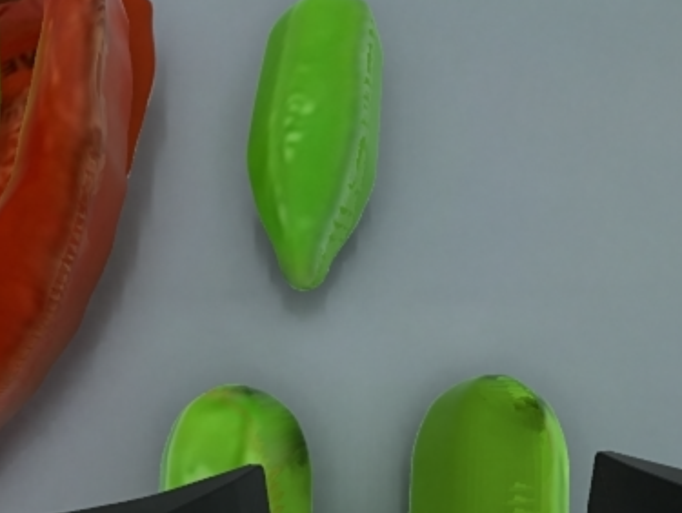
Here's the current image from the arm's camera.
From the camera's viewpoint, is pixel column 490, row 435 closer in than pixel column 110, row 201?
yes
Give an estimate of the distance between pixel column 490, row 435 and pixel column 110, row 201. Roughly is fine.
approx. 14 centimetres
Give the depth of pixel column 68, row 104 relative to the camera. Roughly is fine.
approx. 16 centimetres
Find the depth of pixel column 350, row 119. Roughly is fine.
approx. 19 centimetres
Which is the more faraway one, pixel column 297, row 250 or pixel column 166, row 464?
pixel column 297, row 250
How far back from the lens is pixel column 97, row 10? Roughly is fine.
approx. 17 centimetres
